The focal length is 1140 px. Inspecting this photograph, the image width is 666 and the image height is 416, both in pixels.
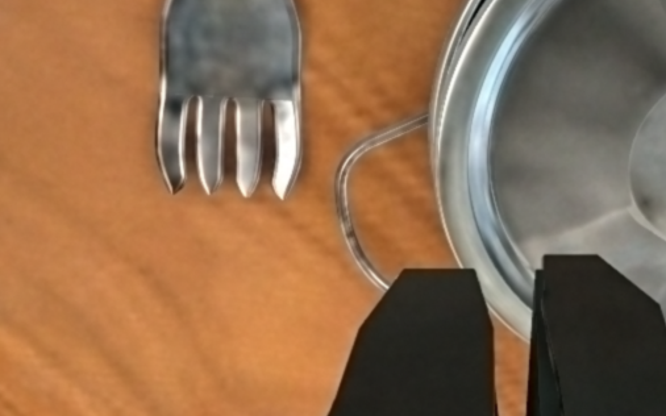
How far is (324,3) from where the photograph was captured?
211mm

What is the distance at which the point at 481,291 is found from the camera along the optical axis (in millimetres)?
109

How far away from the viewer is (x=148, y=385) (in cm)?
25.3

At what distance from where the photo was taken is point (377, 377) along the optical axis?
0.101 meters

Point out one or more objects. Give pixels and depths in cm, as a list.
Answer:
- fork (202, 32): 21.1 cm

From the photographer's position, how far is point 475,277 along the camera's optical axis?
11.1cm

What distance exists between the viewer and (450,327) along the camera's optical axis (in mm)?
106

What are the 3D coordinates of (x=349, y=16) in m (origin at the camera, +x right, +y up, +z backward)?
(0.003, 0.035, -0.212)

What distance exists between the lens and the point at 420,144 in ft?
0.734

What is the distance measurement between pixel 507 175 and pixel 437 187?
1.3 centimetres

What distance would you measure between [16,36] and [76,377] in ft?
0.253

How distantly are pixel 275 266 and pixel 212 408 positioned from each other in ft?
0.131

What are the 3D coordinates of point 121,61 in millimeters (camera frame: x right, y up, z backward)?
(-39, 27, -217)

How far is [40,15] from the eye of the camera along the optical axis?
0.701 feet
